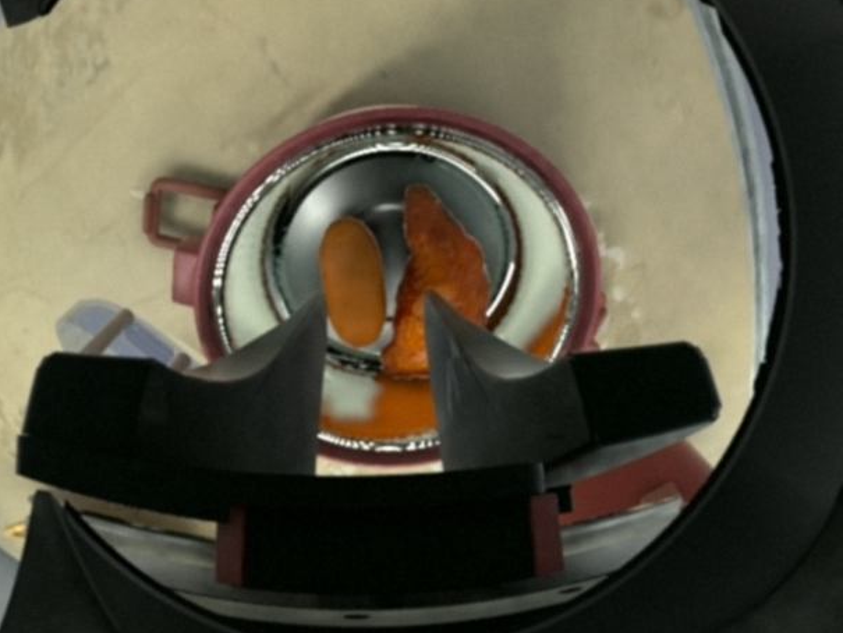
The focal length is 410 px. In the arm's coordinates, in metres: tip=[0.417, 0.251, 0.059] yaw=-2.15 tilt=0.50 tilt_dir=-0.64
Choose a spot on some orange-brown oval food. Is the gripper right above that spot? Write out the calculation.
Orange-brown oval food: at (347, 303)
Spot straight below the gripper: (370, 258)
Offset right in the image ≈ -0.010 m
Offset up in the image ≈ -0.021 m
Image right, in the arm's axes = (cos(yaw), sin(yaw)) = (cos(-2.15), sin(-2.15)) = (-0.547, -0.837)
Image up, in the arm's axes = (-sin(yaw), cos(yaw)) = (0.837, -0.547)
Move = offset right × image right + offset up × image up = -0.010 × (-0.547, -0.837) + (-0.021) × (0.837, -0.547) = (-0.012, 0.020) m
Goal = tip + move = (0.417, 0.251) + (-0.012, 0.020) = (0.405, 0.271) m
Distance to move = √((-0.012)² + 0.020²) = 0.023 m
Lined up (within 0.02 m)? 0.023 ≥ 0.02, so no
